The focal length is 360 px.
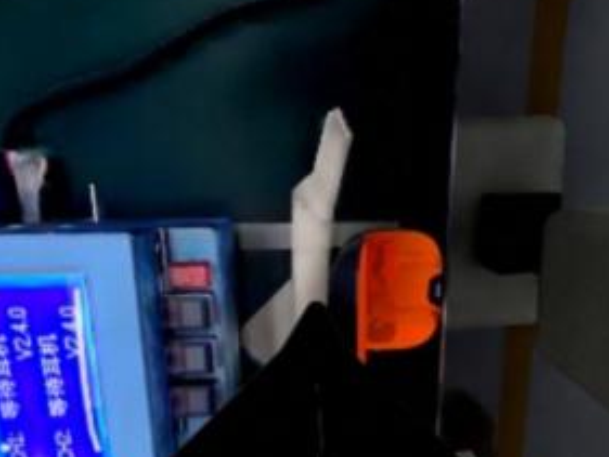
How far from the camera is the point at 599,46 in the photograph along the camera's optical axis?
2.763 ft

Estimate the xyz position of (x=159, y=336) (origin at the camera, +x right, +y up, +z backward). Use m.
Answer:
(-0.055, -0.044, -0.145)

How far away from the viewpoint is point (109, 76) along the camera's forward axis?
15.8 centimetres

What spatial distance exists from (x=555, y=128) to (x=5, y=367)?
882 mm

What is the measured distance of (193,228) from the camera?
0.141 m

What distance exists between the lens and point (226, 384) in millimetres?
150

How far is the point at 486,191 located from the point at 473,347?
1.637 ft

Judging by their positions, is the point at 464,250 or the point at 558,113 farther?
the point at 558,113

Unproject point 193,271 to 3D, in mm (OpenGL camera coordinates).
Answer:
(-39, -17, -139)

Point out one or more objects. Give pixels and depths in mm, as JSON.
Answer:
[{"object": "earbud case", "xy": [386, 293], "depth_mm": 156}, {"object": "blue tester", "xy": [131, 371], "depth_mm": 135}]

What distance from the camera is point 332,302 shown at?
0.107m

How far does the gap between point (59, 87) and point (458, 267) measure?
744 mm

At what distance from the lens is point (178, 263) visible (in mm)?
141

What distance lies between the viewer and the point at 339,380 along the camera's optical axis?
0.208 ft

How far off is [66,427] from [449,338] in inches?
39.29

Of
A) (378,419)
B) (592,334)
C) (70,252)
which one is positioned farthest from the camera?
(592,334)

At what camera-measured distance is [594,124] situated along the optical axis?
0.866 m

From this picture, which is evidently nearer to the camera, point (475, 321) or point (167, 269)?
point (167, 269)
